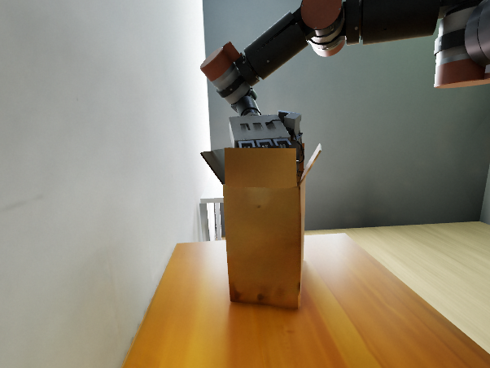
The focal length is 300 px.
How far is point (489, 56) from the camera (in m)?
0.517
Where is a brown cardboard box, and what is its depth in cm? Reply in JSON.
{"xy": [256, 279], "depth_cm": 52.2}
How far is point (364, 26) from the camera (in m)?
0.624
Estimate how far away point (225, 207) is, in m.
0.496
